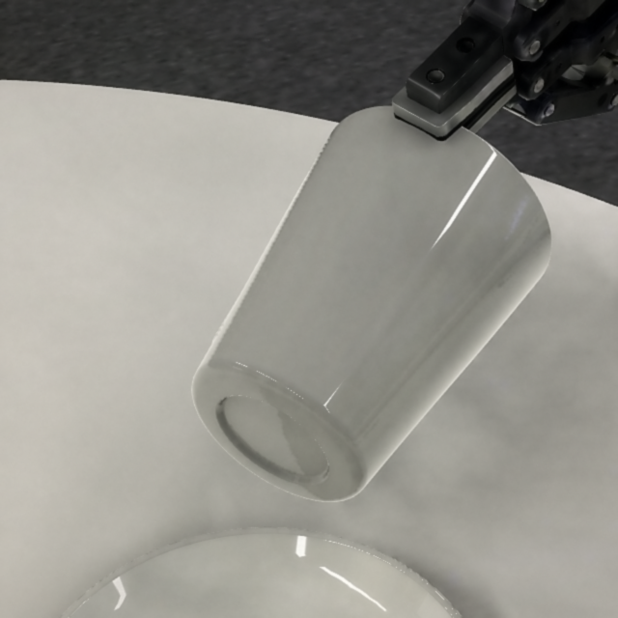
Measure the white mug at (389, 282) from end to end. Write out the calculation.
True size ≈ 12.9 cm
Edges: (269, 483), (477, 136)
Size in the image = √((477 − 269)² + (483 − 136)²) = 405 px
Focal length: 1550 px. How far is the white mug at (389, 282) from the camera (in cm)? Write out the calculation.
Distance = focal length × true size / size in the image = 1550 × 12.9 / 405 = 49.4 cm
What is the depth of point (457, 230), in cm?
48.3
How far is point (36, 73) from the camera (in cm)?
215.9
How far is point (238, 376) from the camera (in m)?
0.460
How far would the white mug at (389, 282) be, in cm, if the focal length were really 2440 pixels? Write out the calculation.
Distance = focal length × true size / size in the image = 2440 × 12.9 / 405 = 77.7 cm
